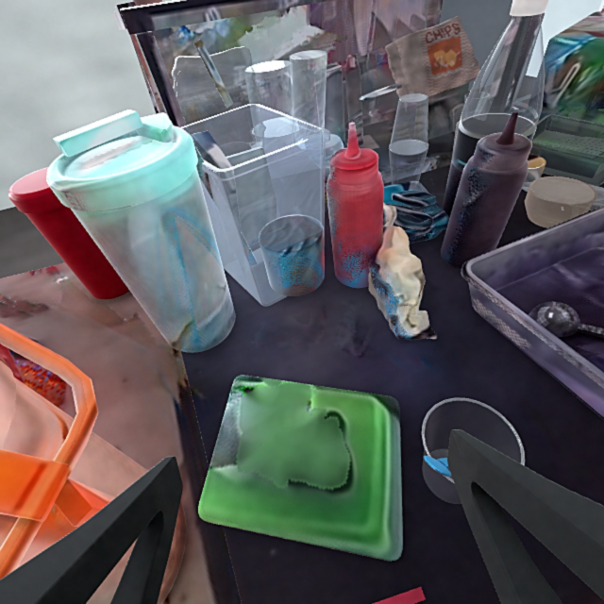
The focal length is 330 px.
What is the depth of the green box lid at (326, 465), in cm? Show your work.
True size ≈ 17.4 cm
Opposite edges: (216, 441), (400, 481)
Size in the image = √((400 − 216)² + (481 − 441)²) = 188 px
Depth = focal length × true size / size in the image = 330 × 17.4 / 188 = 30.5 cm
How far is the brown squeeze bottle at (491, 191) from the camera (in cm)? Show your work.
True size ≈ 6.8 cm
Opposite edges: (460, 178), (516, 202)
Size in the image = √((516 − 460)² + (202 − 178)²) = 61 px
Depth = focal length × true size / size in the image = 330 × 6.8 / 61 = 36.8 cm
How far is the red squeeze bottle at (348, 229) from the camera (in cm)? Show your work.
True size ≈ 6.3 cm
Opposite edges: (330, 229), (382, 229)
Size in the image = 382 − 330 = 52 px
Depth = focal length × true size / size in the image = 330 × 6.3 / 52 = 40.0 cm
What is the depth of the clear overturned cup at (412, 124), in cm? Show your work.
True size ≈ 5.1 cm
Opposite edges: (393, 124), (427, 124)
Size in the image = 427 − 393 = 34 px
Depth = focal length × true size / size in the image = 330 × 5.1 / 34 = 49.5 cm
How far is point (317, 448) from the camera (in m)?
0.310
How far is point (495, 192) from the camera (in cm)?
36.8
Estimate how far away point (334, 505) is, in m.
0.277
